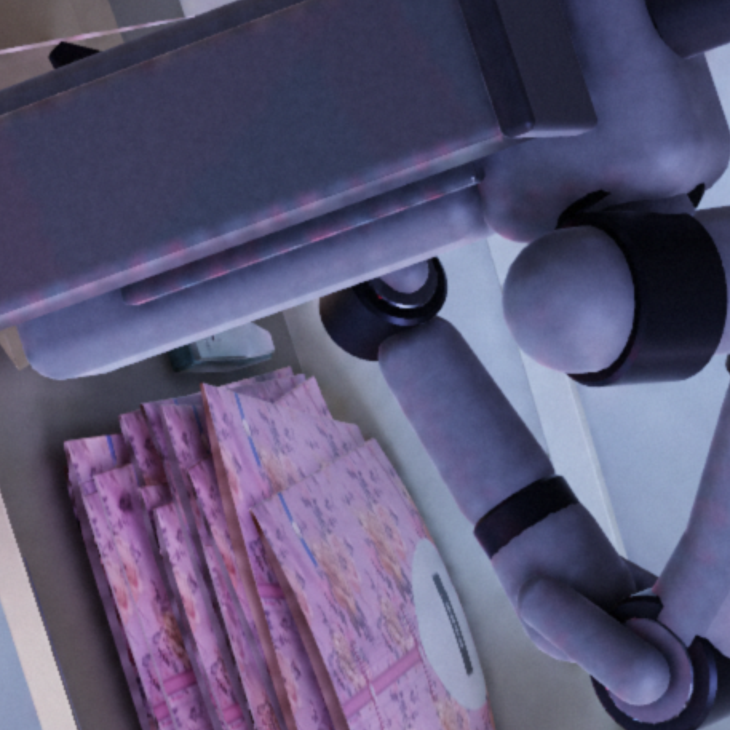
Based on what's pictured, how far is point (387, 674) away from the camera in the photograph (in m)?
3.31

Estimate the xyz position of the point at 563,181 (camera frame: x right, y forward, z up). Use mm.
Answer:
(108, 2690, 101)

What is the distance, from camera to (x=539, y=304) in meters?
2.64

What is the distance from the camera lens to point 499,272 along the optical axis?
11.572 ft

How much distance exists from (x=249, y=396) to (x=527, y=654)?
1.232 ft

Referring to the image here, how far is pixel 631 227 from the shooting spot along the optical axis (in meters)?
2.66

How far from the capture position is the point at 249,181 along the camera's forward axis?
2.60 m

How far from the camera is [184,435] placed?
3182 mm

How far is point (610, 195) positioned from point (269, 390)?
0.78m

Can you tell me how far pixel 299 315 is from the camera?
3.59 metres

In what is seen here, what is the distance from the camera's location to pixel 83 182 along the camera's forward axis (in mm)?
2627

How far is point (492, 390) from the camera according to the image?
2929 mm

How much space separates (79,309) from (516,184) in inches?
10.48

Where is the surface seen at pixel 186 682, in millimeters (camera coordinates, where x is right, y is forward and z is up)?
(-114, 3122, -202)

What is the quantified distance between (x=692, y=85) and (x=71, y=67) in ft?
1.17

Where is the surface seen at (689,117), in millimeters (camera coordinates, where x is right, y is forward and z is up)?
(177, 2685, 135)
